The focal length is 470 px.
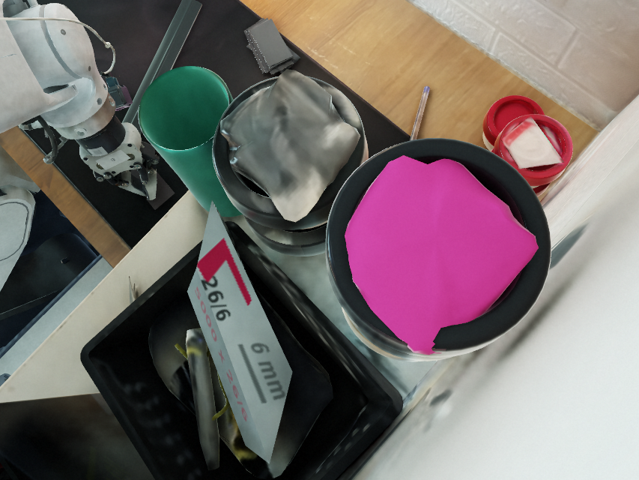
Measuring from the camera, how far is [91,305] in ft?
1.070

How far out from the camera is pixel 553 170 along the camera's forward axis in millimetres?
492

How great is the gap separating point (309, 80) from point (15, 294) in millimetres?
1243

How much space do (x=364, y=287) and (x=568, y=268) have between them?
8.1 centimetres

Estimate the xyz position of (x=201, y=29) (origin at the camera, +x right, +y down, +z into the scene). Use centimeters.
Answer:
(-19.4, -34.7, 78.0)

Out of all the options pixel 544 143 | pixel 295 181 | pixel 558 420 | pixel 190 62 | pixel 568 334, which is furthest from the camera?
pixel 190 62

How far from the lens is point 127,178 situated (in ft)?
2.177

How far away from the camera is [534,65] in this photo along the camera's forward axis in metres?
0.673

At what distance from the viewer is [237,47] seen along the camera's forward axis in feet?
2.507

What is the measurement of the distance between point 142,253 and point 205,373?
0.346 ft

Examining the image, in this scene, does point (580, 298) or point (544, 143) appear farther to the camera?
point (544, 143)

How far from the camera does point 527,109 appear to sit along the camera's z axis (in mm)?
633

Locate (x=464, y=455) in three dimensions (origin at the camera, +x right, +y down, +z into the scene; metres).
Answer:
(0.035, 0.052, 0.115)

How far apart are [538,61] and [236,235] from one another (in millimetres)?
577

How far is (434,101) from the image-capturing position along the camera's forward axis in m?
0.707

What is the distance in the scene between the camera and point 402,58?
73.1cm

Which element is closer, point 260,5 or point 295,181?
point 295,181
